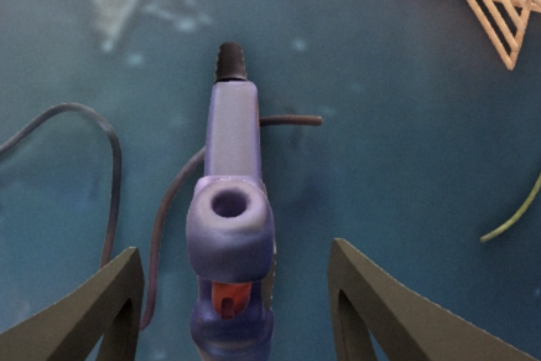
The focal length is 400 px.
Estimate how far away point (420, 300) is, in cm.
6.8
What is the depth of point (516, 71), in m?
0.19
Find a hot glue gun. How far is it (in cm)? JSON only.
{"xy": [233, 346], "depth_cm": 11.1}
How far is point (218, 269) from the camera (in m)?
0.09
